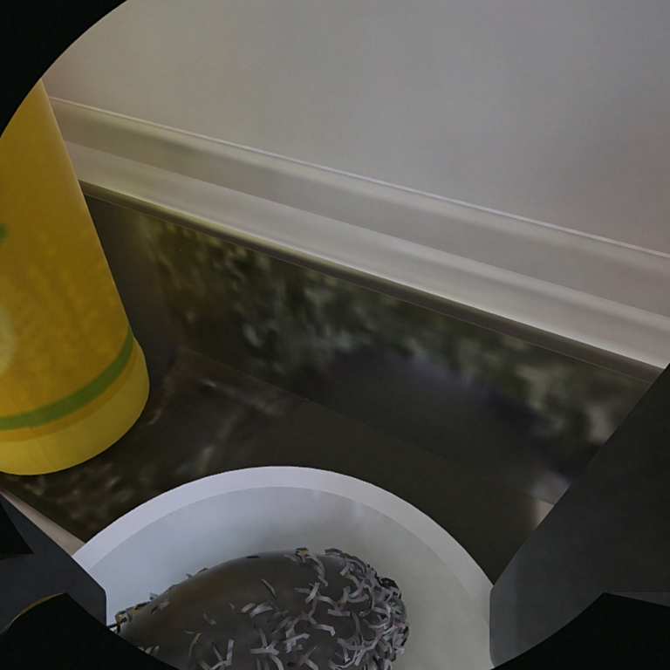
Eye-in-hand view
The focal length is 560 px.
Question: Find out if point (314,476) is farther than 0.2 metres from the camera
Format: JSON
Answer: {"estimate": false}

Question: How far is point (75,558) from where the picture was taken? I need it in m. Format: JSON
Answer: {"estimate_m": 0.110}

Question: Which is more close to camera, point (615,444) or point (177,594)? Format: JSON
Answer: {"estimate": "point (615,444)"}

Question: Find the distance between point (177,594) and point (615,444). I need it in m. Format: JSON
Answer: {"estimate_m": 0.072}

Question: Can you tell me whether point (239,518) or point (526,569) is closer to the camera? Format: JSON
Answer: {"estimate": "point (526,569)"}

Question: Under 0.23 metres from the camera, point (444,561)? Format: JSON
Answer: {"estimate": true}

